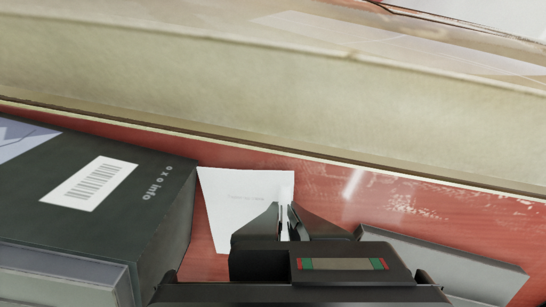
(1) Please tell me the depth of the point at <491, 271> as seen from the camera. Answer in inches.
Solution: 7
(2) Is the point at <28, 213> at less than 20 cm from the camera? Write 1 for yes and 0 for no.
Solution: 1
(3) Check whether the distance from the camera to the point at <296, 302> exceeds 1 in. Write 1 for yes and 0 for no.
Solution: 1
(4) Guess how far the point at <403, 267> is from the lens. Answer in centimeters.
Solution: 8
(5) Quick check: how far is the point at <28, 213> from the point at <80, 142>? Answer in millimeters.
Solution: 57
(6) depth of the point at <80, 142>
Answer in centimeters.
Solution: 14
